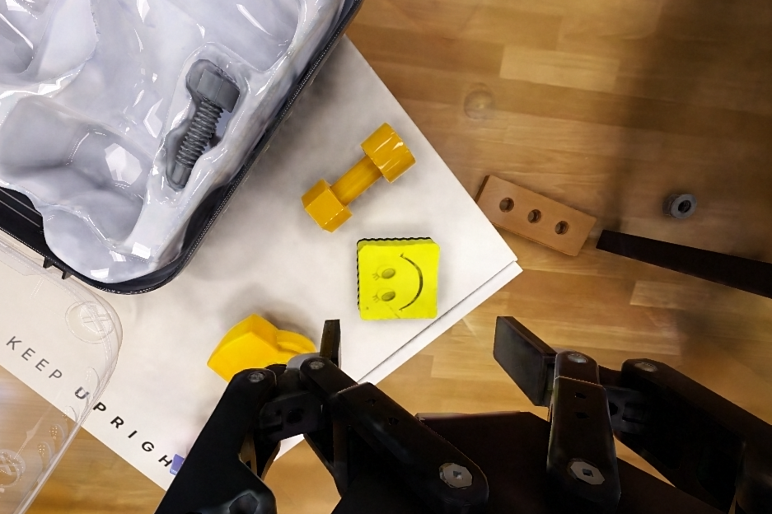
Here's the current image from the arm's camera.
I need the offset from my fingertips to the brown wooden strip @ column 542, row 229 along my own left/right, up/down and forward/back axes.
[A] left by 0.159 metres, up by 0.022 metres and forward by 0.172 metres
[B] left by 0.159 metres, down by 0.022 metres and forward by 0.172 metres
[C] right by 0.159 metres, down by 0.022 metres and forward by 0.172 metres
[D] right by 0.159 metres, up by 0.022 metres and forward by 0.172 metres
D
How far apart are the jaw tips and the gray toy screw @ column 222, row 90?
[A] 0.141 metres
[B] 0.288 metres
A
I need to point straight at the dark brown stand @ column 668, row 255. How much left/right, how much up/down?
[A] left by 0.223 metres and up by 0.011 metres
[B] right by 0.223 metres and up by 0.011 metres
B
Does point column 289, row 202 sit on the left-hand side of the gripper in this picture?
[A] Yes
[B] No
A
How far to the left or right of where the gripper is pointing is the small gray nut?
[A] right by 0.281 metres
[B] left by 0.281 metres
A
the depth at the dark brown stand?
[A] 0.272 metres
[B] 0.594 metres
A
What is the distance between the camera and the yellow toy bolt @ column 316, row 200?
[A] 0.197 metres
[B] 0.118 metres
A
